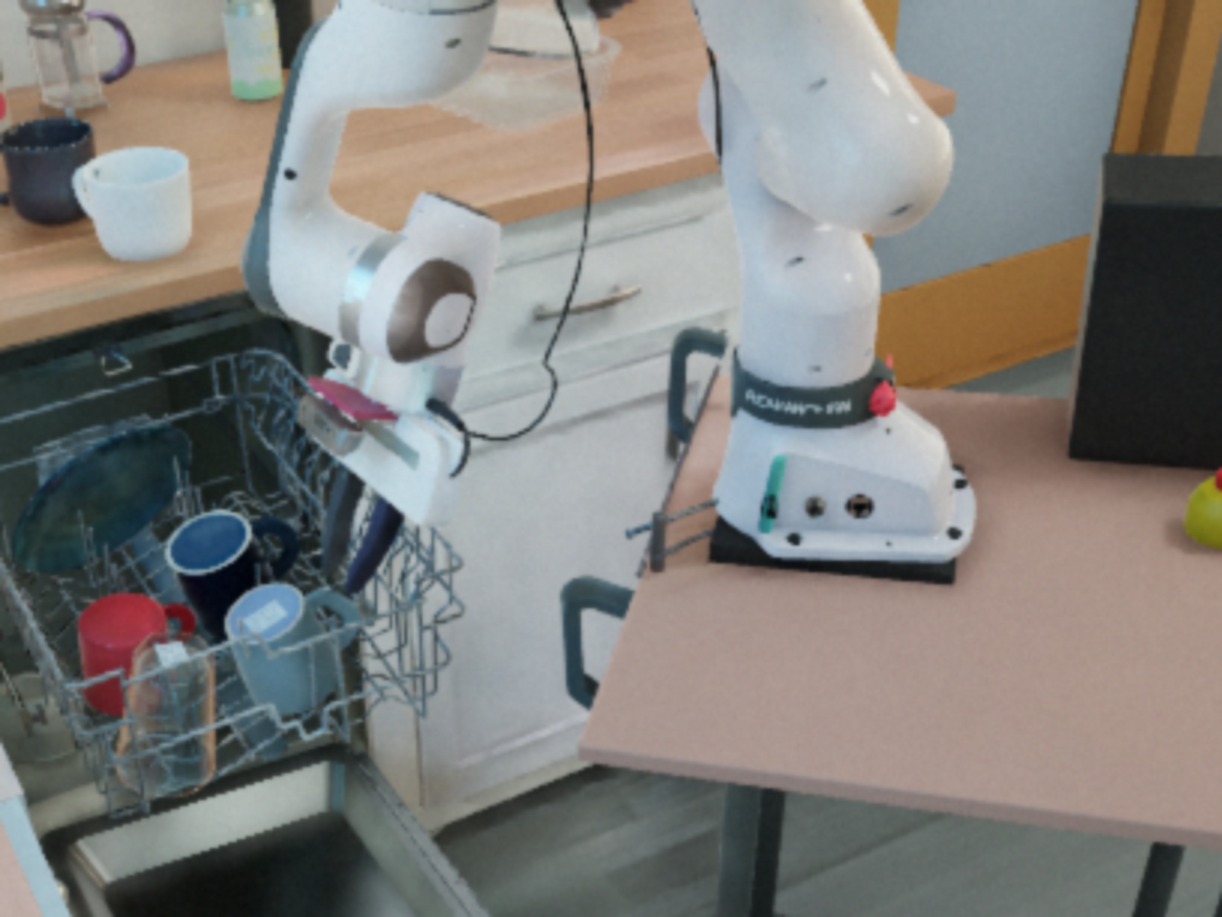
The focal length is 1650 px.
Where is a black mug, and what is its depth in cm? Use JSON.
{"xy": [43, 142], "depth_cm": 174.1}
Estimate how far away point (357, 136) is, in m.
1.904
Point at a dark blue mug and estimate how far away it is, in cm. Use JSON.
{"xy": [229, 573], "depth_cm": 151.7}
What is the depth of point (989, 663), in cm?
127.0
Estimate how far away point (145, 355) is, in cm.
220.5
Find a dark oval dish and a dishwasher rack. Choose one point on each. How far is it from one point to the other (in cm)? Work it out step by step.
Dark oval dish: pixel (118, 498), depth ≈ 166.9 cm
Dishwasher rack: pixel (262, 732), depth ≈ 153.4 cm
Gap across the image ≈ 27.2 cm
Depth gap = 166.9 − 153.4 = 13.5 cm
Distance = √(gap across the image² + depth gap²) = √(27.2² + 13.5²) = 30.4 cm
